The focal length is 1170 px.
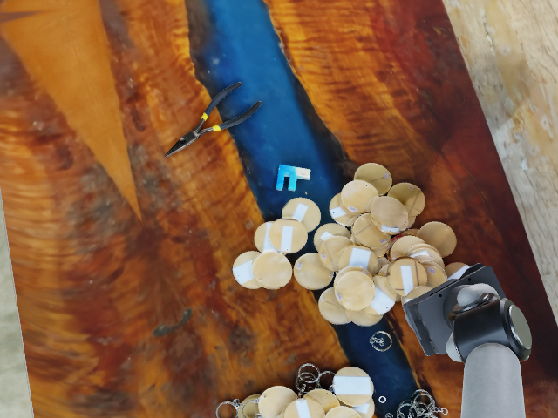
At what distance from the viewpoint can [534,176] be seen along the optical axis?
1.912m

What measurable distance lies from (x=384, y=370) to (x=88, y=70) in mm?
568

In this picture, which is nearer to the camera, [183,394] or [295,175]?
[183,394]

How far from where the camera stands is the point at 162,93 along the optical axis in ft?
5.178

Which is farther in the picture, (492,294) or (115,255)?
(115,255)

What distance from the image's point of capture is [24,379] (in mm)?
2149

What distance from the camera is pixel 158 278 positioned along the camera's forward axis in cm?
145.3

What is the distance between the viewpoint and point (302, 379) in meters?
1.403

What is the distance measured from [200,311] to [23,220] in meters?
0.254

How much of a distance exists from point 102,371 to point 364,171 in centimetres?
43.7

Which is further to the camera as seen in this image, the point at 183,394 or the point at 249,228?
the point at 249,228

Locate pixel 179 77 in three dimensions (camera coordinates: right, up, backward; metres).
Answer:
(-0.136, 0.180, -1.593)

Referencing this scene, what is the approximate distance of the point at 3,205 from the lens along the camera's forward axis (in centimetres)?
147.7

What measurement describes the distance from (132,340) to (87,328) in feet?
0.184

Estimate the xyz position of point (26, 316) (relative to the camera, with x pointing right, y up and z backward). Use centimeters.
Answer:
(-30.6, -13.1, -141.2)

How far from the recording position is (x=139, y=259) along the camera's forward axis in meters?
1.463

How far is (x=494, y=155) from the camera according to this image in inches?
62.53

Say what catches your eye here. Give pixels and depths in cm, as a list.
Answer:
- wooden tag (411, 271): 146.9 cm
- key tag (274, 404): 138.6 cm
